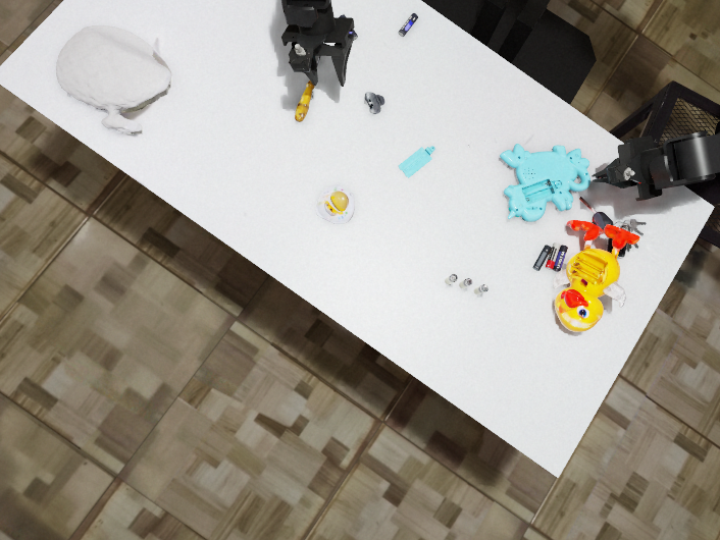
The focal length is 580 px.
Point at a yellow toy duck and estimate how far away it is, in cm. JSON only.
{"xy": [600, 280], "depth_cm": 97.9}
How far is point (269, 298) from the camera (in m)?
1.888
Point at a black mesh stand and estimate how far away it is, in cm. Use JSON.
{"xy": [662, 109], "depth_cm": 146.6}
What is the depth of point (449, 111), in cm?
108.6
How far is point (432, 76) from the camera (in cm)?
109.4
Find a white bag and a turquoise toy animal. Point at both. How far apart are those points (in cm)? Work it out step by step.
White bag: pixel (120, 75), depth ≈ 97.8 cm
Turquoise toy animal: pixel (540, 172), depth ≈ 105.7 cm
Offset across the image ≈ 74.5 cm
Depth offset = 105.7 − 97.8 = 7.9 cm
Distance = √(offset across the image² + depth offset²) = √(74.5² + 7.9²) = 74.9 cm
